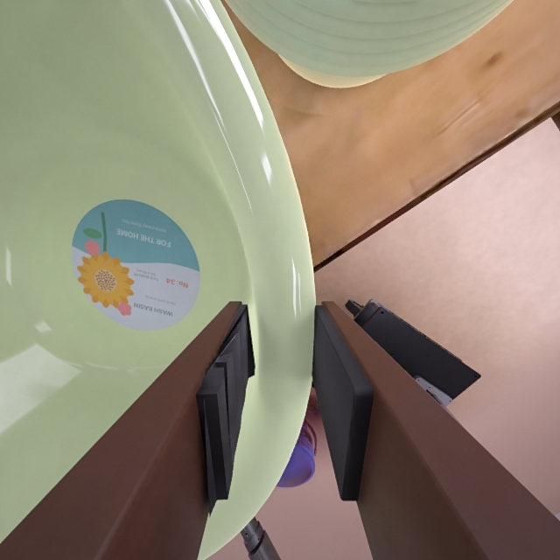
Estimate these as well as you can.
Is the bowl @ x=305, y=66 or the spot at pixel x=151, y=539 the nearer one?
A: the spot at pixel x=151, y=539
B: the bowl @ x=305, y=66
A: the spot at pixel x=151, y=539
Tell me how far into the scene the spot at pixel x=54, y=72 sits, measured from the camera.
A: 6 cm
B: 22 cm
C: 3 cm
D: 11 cm
D: 11 cm
Tell me how far into the scene the spot at pixel x=50, y=350 sits, measured from the camera.
A: 13 cm
B: 9 cm
C: 20 cm
C: 20 cm
Order the spot at pixel x=53, y=359 and the spot at pixel x=168, y=137 by distance to the camera: which is closest?
A: the spot at pixel x=53, y=359
B: the spot at pixel x=168, y=137
B: the spot at pixel x=168, y=137
